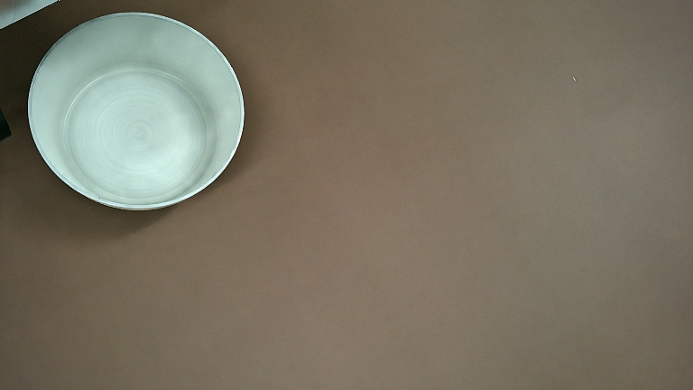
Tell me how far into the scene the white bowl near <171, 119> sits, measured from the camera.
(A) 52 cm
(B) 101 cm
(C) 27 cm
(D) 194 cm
A
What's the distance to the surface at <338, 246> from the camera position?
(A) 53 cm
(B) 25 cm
A
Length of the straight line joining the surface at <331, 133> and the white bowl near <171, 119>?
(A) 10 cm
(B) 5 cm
A
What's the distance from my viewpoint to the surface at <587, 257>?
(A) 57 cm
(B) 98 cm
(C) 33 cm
A
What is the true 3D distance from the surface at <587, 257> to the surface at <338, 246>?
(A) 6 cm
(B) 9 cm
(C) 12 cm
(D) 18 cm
D
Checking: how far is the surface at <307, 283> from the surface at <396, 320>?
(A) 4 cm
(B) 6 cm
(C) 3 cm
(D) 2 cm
B
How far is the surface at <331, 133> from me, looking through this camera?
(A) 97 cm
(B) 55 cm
B
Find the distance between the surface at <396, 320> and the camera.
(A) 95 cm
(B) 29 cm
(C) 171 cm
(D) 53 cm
D
